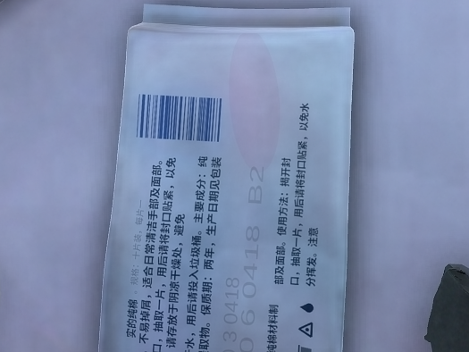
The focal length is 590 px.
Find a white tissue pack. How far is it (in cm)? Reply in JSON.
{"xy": [244, 194], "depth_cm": 10.3}
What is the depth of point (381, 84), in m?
0.123
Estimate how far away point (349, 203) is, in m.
0.122
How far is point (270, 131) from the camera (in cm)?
10.3
